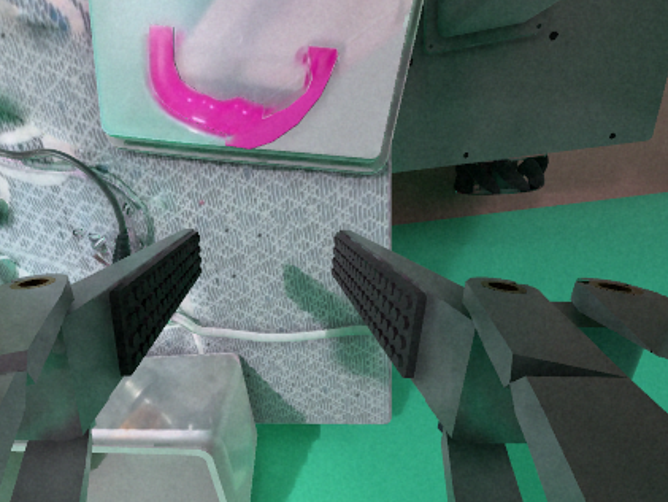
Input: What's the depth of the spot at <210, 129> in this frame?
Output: 152 mm
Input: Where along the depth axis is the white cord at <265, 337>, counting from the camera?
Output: 211 mm
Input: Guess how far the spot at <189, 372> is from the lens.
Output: 191 mm
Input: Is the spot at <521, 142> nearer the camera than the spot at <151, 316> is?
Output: no
